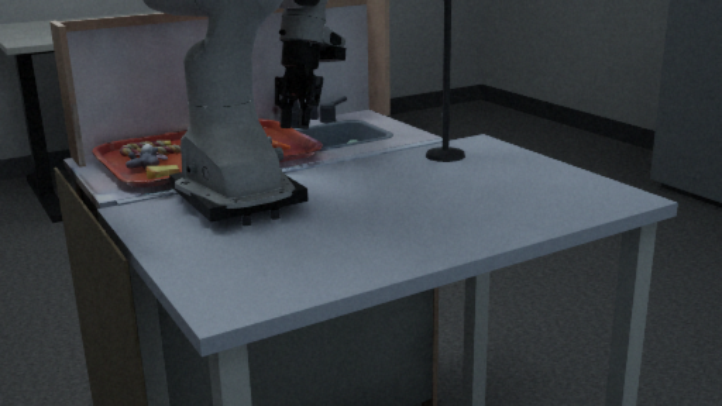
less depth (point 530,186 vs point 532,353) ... point 530,186
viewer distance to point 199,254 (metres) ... 1.18
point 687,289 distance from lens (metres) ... 2.63
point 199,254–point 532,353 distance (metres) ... 1.37
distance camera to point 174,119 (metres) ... 1.72
